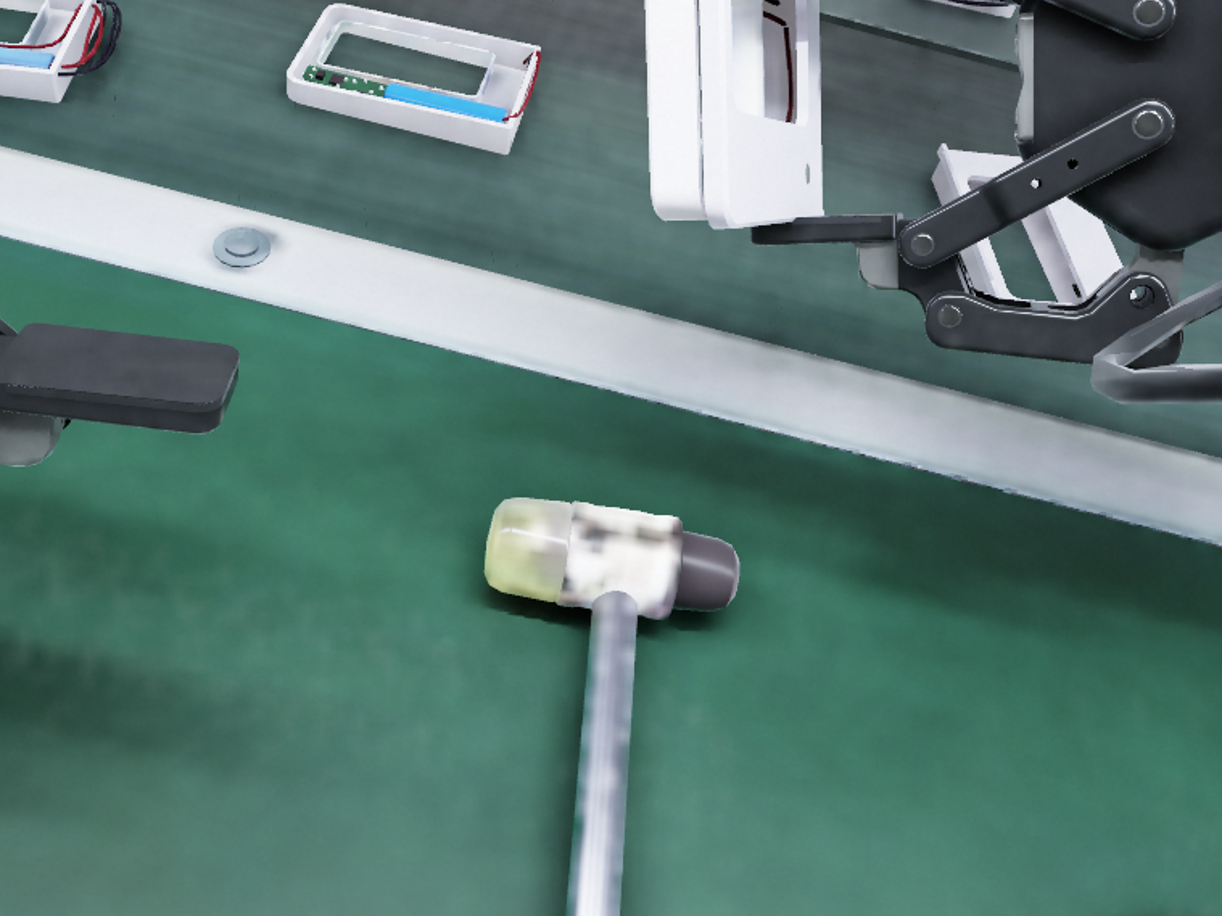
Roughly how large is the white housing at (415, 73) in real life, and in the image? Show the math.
Actual span ≈ 10.0 cm
Opposite edges: (302, 45), (527, 102)
Span in pixels = √((527 - 302)² + (102 - 45)²) = 232 px
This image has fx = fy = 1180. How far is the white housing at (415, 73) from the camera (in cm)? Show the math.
Depth = focal length · actual span / span in pixels = 1180 · 10.0 / 232 = 50.9 cm
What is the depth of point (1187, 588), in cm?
40.9
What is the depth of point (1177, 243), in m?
0.278
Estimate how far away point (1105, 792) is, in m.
0.351
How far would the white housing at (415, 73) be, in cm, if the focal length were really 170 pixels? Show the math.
Depth = focal length · actual span / span in pixels = 170 · 10.0 / 232 = 7.3 cm
